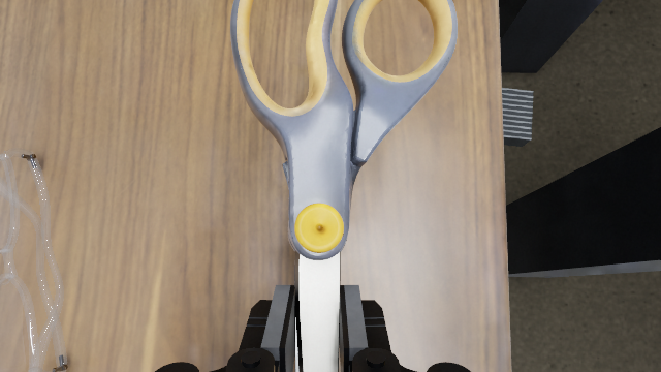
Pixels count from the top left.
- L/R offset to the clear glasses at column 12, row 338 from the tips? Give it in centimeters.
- left: 17.1 cm
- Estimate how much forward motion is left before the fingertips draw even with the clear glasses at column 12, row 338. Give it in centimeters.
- 9.3 cm
